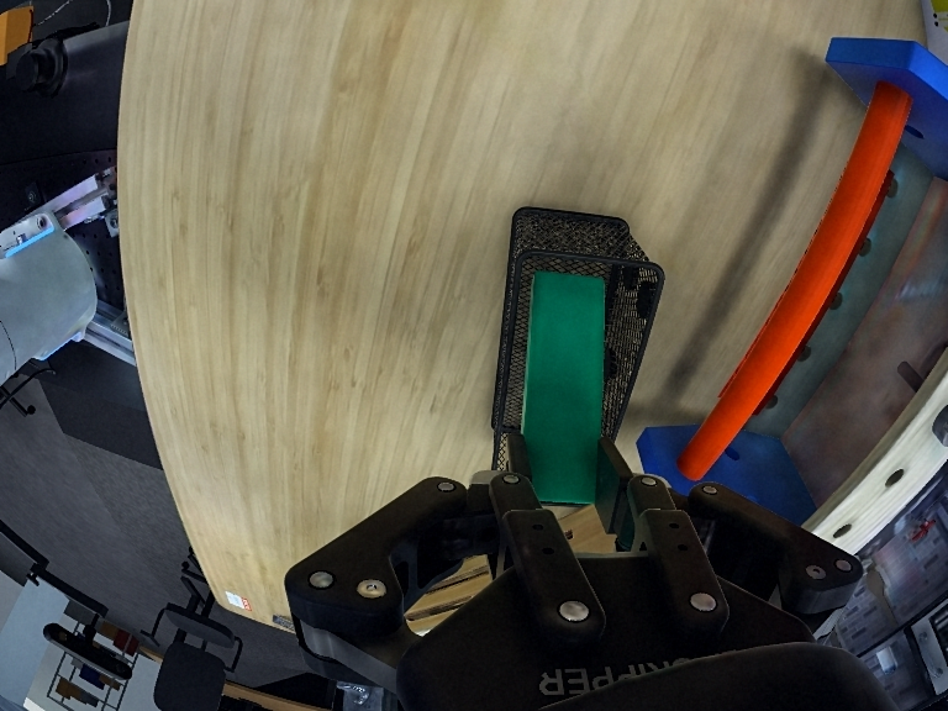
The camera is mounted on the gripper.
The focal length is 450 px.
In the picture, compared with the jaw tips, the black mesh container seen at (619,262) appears higher.
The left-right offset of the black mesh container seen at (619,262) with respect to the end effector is 2.2 cm to the right.
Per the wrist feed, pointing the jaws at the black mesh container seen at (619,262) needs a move up.
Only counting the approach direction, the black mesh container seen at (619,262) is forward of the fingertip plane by 0.8 cm.
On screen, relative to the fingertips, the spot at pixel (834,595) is lower.
